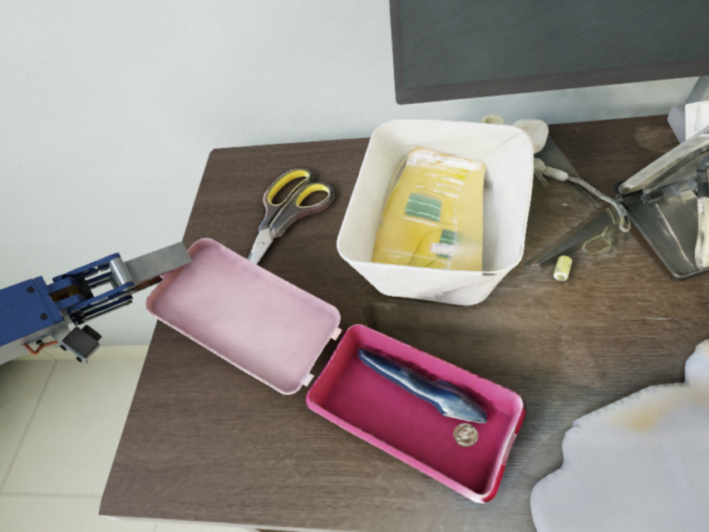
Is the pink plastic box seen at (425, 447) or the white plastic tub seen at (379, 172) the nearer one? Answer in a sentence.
The closer one is the pink plastic box.
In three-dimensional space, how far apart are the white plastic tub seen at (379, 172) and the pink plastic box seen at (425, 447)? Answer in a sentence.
My estimate is 272mm.
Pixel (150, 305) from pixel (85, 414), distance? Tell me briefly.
Roughly 1072mm in a straight line.
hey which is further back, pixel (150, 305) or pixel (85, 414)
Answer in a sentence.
My answer is pixel (85, 414).
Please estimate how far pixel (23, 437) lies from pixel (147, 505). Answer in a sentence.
They're about 1162mm apart.
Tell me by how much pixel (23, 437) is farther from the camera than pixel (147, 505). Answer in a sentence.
Pixel (23, 437) is 869mm farther back.
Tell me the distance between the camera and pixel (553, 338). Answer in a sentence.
Its depth is about 434mm.
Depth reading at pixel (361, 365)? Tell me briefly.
Depth: 436mm.
